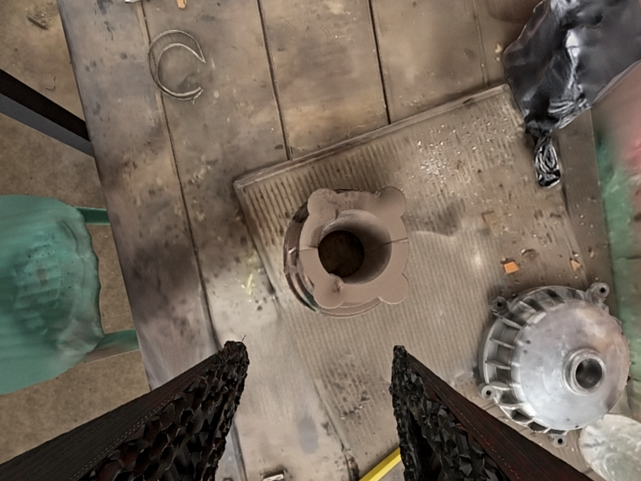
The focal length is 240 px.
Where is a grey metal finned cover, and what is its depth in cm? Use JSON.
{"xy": [546, 368], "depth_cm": 28.3}
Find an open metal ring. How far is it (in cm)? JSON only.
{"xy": [184, 100], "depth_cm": 27.6}
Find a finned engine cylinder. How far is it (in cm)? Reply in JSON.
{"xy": [364, 295], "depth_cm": 19.4}
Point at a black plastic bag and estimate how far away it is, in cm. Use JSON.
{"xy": [552, 56], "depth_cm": 25.4}
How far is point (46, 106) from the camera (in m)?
0.413
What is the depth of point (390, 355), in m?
0.313
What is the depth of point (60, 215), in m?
0.442
